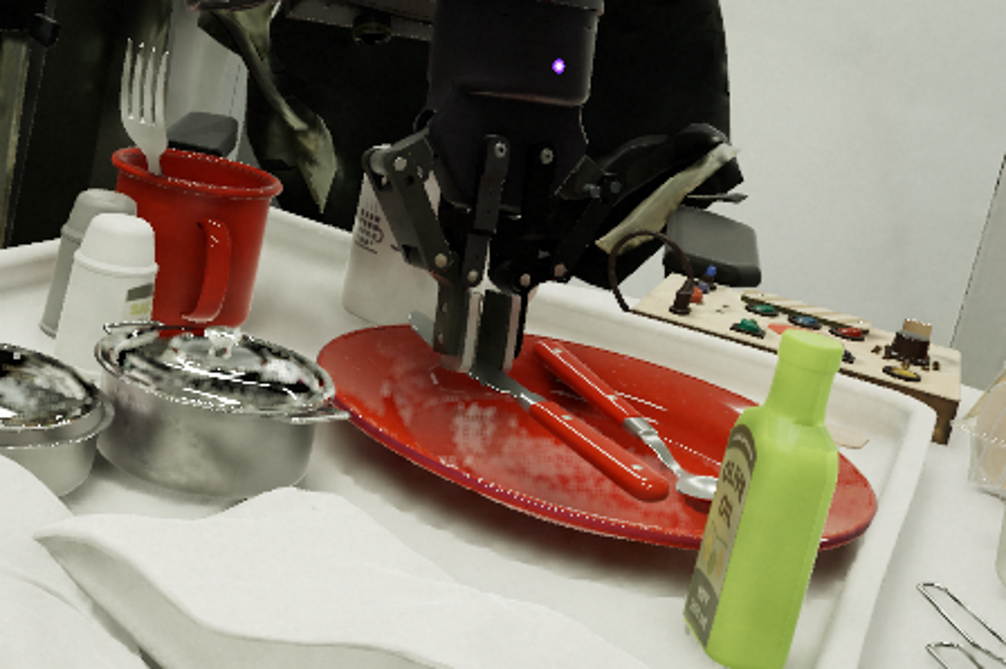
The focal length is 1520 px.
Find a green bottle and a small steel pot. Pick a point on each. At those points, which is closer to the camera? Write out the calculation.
Green bottle: at (748, 555), depth ≈ 52.0 cm
Small steel pot: at (259, 450), depth ≈ 58.1 cm
Compare the depths: 52.0 < 58.1
Closer to the camera: green bottle
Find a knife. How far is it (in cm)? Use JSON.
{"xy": [638, 479], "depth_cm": 58.7}
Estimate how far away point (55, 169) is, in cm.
197.0
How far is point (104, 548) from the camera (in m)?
0.429
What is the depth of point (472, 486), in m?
0.590
